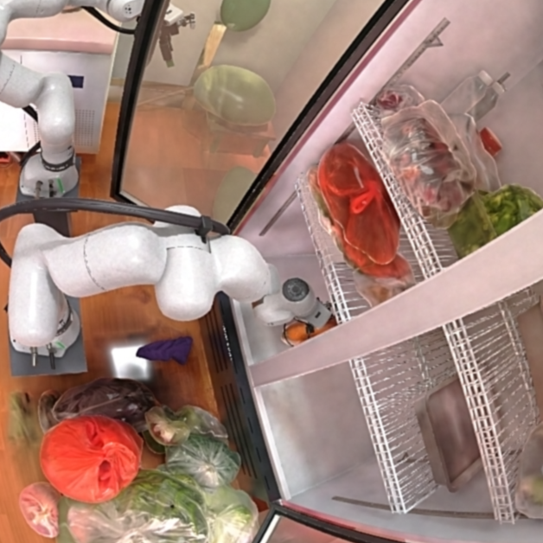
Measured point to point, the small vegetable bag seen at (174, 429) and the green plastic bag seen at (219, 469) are 237 mm apart.
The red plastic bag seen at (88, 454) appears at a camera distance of 808 mm.
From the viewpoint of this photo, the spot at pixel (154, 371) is 1341 mm away.
